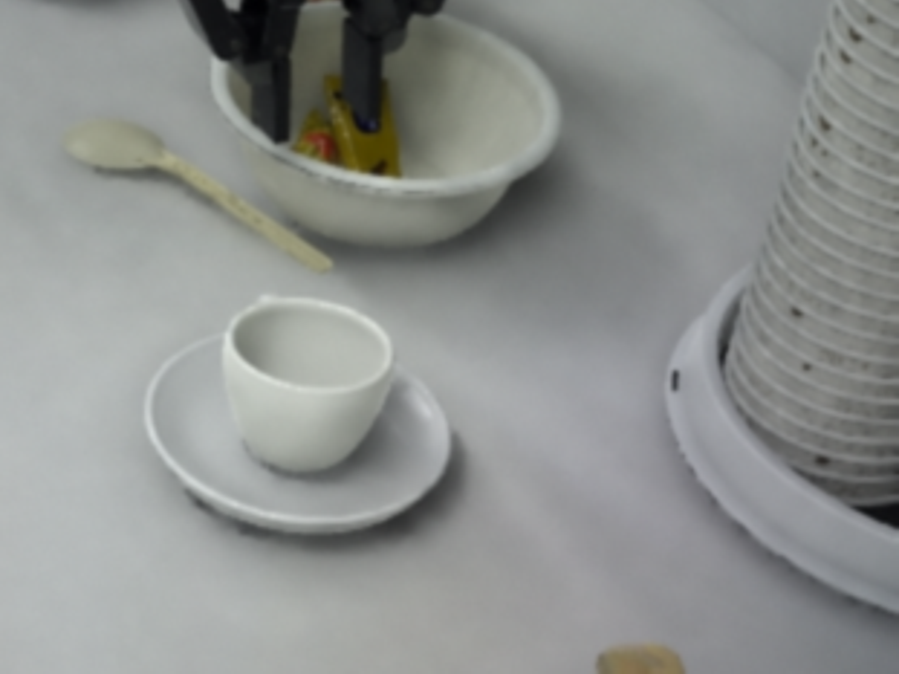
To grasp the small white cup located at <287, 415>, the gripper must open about 2.4 in.
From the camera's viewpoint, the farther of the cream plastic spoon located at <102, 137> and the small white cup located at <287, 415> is the cream plastic spoon.
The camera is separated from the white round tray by 42.2 in.
